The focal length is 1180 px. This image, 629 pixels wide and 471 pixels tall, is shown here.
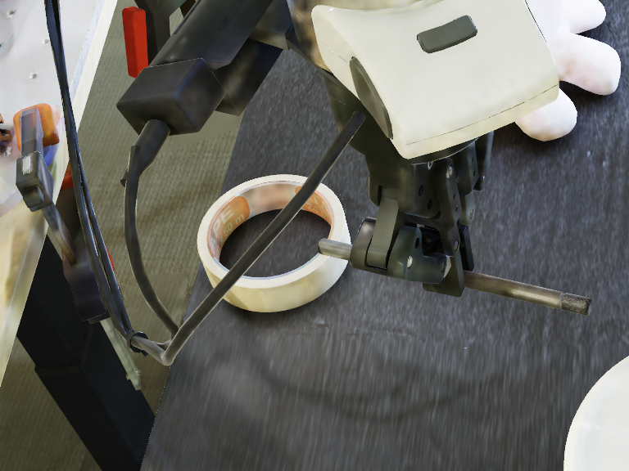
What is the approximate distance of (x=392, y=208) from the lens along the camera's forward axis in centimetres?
52.1

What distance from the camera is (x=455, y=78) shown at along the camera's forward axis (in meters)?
0.416

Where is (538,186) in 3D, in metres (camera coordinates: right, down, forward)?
(0.141, -0.031, 0.739)

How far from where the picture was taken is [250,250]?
17.90 inches

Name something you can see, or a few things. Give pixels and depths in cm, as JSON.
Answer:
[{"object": "beige tape roll", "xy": [287, 187], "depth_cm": 75.0}, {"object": "thin rod", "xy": [527, 295], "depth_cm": 59.6}]

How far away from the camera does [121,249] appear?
1781mm

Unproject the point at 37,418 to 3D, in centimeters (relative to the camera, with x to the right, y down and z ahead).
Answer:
(-37.8, 25.0, 160.5)

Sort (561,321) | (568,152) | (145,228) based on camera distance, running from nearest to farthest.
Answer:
(561,321), (568,152), (145,228)

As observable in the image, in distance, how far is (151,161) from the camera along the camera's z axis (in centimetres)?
47.5

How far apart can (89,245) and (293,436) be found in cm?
15.6

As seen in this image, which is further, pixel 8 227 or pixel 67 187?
pixel 67 187

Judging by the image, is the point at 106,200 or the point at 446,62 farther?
the point at 106,200

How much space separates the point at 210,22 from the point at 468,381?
0.266m

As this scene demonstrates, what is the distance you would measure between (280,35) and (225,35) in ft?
0.078

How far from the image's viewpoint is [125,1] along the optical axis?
219.4 centimetres

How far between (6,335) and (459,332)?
28.4 centimetres

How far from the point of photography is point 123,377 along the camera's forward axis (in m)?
1.301

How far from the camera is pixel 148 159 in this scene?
474 millimetres
